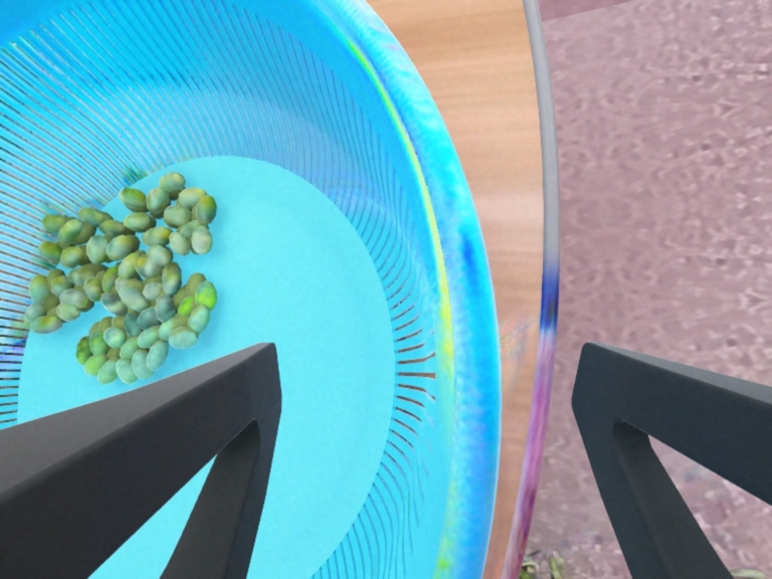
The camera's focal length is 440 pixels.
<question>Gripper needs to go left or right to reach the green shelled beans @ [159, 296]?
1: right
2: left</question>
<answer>2</answer>
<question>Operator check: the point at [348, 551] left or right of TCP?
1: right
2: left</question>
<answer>2</answer>
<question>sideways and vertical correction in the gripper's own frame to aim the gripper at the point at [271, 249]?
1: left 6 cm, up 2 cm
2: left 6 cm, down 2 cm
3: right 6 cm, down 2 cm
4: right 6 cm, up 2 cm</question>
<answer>2</answer>
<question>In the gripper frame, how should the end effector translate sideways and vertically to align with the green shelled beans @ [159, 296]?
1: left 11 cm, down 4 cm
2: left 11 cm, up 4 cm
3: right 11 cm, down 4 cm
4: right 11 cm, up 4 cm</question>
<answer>1</answer>
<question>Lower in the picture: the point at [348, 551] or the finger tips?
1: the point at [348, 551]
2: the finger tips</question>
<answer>1</answer>
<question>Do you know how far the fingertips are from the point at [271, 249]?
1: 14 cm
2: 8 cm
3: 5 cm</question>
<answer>1</answer>
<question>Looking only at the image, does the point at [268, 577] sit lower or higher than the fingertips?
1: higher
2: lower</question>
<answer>2</answer>
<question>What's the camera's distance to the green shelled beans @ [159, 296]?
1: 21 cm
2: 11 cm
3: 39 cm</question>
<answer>1</answer>
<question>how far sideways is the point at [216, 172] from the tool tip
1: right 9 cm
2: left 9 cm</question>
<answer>2</answer>
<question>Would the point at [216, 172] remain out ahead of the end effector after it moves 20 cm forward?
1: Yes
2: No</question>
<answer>2</answer>
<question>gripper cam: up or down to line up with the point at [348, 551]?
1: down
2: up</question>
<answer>1</answer>
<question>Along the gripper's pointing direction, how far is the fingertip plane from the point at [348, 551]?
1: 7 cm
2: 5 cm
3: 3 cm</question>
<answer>3</answer>
